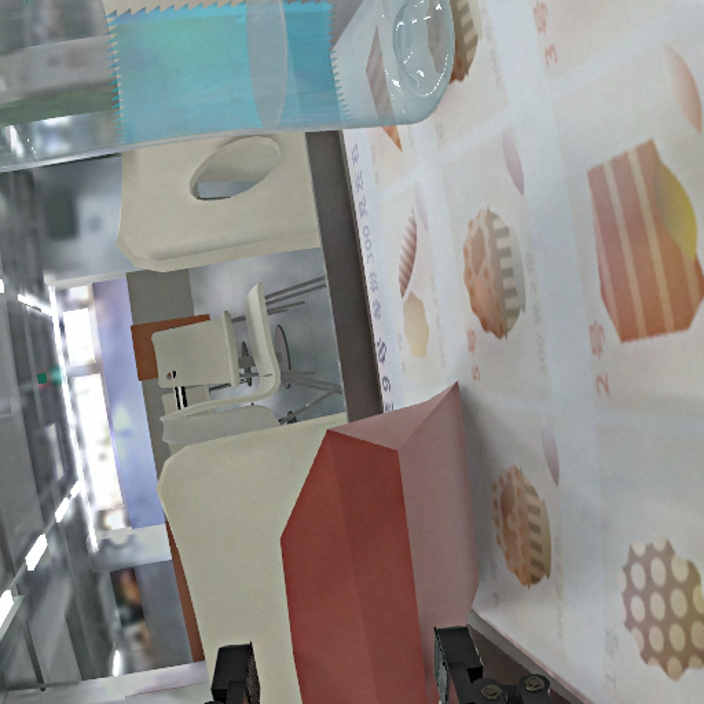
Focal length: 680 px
(1) Tell which is farther away: point (349, 149) or point (528, 88).
Solution: point (349, 149)
(2) If I'm looking through this camera, how far away is the clear water bottle at (231, 70) in centimetres? Digits only.
Solution: 18.6
(3) What distance is the red box at (370, 552) from the camera at in centimetres? Digits only.
Solution: 16.3
(4) Depth check: is point (513, 238) in front of point (520, 695) from the camera's point of view? True or false?
Solution: false
(5) camera to point (659, 183) distance pls
(Unit: centimetres) Digits only.
Solution: 13.7
(6) Is it point (190, 178) or point (418, 608) that's closer to the camera?
Solution: point (418, 608)
